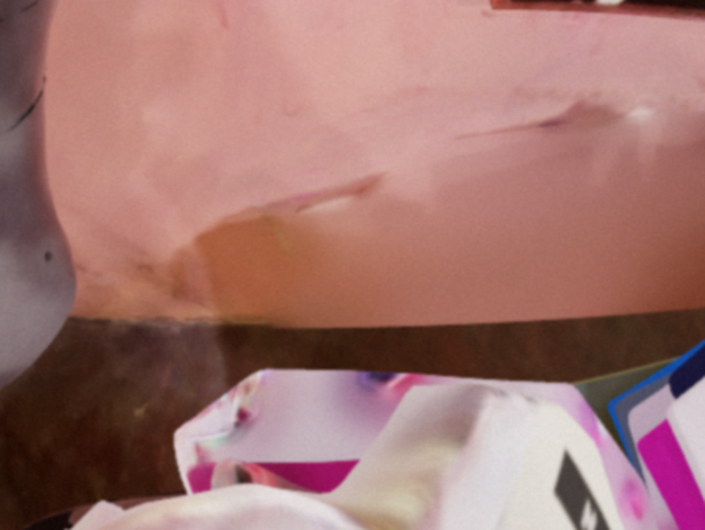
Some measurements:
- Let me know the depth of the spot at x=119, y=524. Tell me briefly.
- Close to 100 millimeters.
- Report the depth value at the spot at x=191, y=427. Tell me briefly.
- The camera is 328 millimeters from the spot at x=191, y=427.
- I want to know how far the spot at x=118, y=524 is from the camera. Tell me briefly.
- Somewhere near 100 millimeters.
